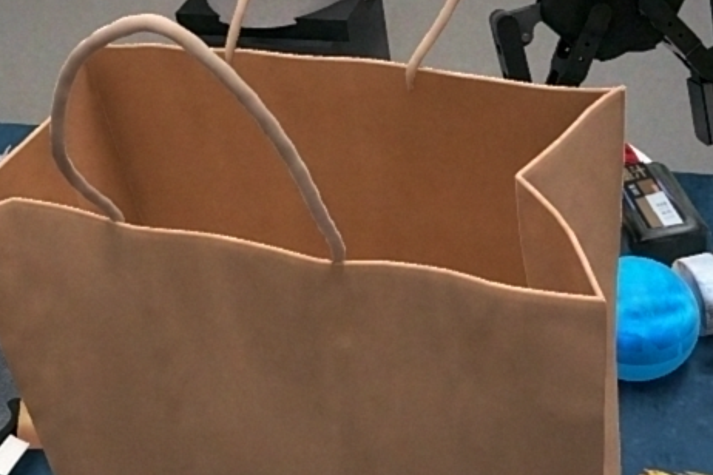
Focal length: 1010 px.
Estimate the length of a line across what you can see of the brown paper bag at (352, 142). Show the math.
Physical span ≈ 20.7 cm
Opposite edges: (21, 142), (625, 142)
Span in pixels = 625 - 21 = 604 px
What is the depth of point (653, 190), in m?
0.599
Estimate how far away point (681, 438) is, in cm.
50.1
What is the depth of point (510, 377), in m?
0.280
